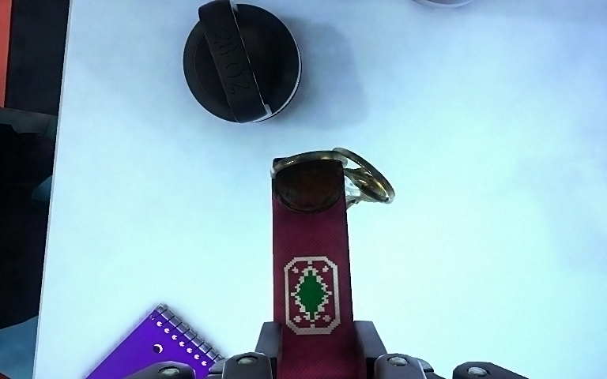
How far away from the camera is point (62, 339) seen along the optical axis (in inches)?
14.87

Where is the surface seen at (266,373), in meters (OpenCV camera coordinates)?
(-0.009, 0.044, 0.111)

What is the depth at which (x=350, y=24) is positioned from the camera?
1.074ft

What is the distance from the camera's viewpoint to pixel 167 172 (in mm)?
350

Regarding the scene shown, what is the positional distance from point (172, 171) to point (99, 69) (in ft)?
0.293

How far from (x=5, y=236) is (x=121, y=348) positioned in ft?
0.876

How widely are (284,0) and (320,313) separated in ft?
0.792

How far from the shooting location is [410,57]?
331mm

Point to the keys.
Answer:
[306, 317]

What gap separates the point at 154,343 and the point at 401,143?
246mm

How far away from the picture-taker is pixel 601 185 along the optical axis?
1.142 feet

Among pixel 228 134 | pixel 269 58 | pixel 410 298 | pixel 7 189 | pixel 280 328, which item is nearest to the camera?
pixel 280 328

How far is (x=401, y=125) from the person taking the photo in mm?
341

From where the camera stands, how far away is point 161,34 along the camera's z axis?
33.0cm

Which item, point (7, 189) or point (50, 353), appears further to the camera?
point (7, 189)

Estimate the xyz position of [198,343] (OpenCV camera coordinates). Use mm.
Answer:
(-83, 123, 368)

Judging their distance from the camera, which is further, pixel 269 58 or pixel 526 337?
pixel 526 337

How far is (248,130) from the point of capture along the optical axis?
343 mm
